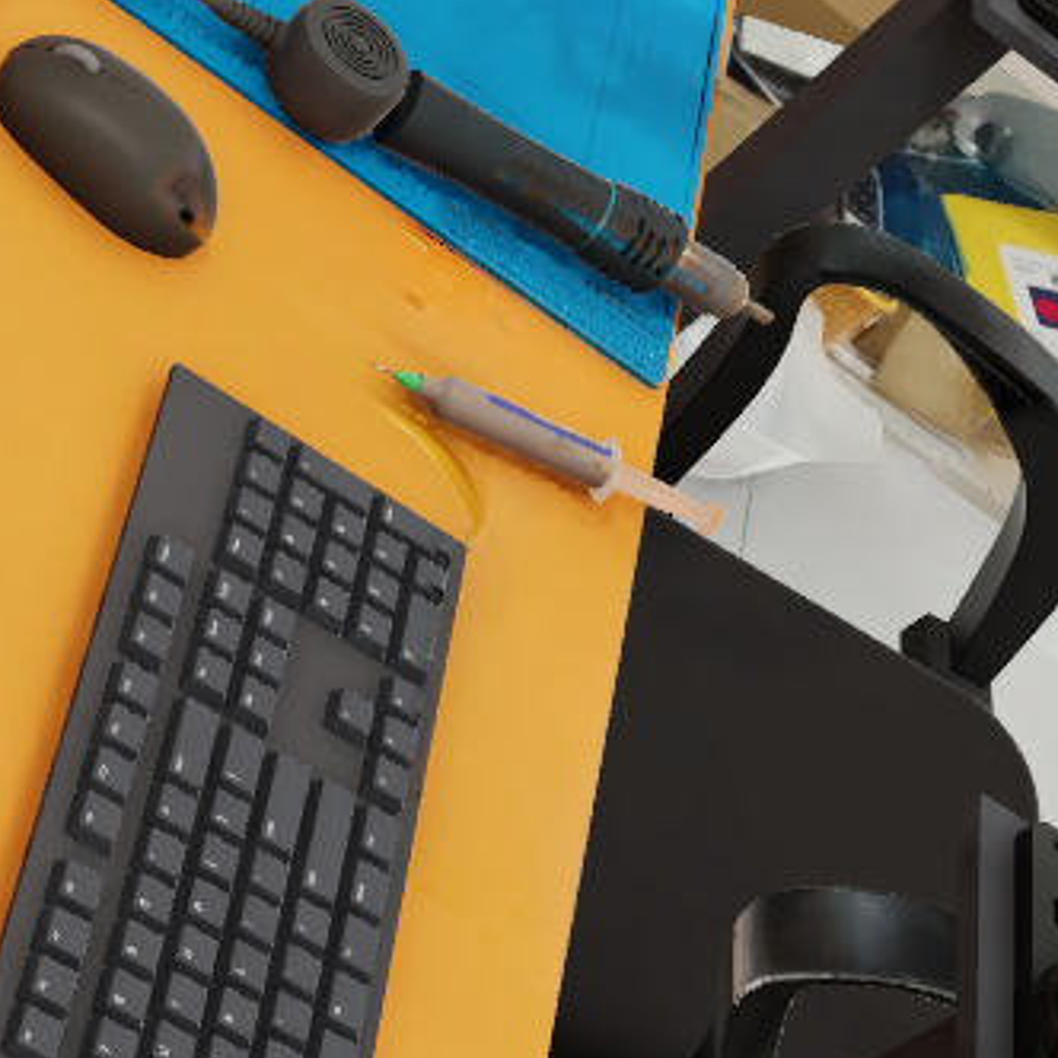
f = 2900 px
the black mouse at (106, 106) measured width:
5.6 centimeters.
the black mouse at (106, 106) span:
10.2 centimeters.
